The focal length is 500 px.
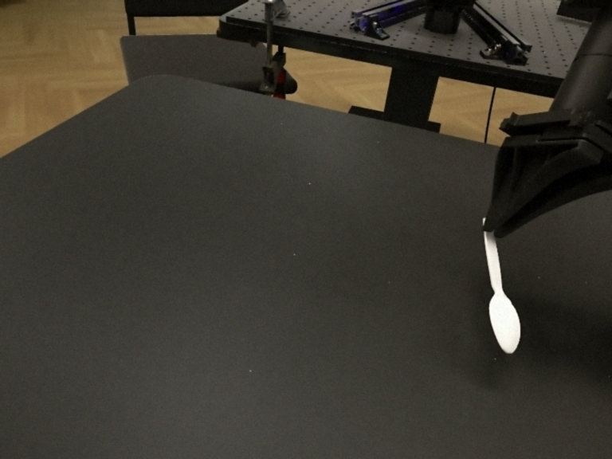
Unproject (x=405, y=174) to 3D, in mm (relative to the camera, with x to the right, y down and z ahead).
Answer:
(128, -70, 651)

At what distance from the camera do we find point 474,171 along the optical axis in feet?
2.208

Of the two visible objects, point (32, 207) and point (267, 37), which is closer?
point (32, 207)

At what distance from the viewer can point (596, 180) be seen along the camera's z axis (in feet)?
1.297

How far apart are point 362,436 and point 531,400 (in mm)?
140

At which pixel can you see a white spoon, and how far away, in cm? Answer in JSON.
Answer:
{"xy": [504, 318], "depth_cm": 39.1}

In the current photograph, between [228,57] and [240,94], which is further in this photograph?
[228,57]

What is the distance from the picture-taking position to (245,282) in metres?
0.468

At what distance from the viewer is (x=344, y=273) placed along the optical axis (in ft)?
1.606

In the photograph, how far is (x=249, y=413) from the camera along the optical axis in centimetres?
36.2

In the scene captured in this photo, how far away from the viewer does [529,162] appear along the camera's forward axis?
0.441 m

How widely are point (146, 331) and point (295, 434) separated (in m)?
0.150

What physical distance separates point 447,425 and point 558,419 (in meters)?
0.088

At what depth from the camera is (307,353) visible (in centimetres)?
40.9

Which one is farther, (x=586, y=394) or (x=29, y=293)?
(x=29, y=293)

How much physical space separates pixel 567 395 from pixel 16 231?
519mm

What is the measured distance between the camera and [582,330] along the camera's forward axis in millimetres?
456

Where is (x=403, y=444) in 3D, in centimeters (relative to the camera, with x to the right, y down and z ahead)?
(6.8, 15.0, 35.3)
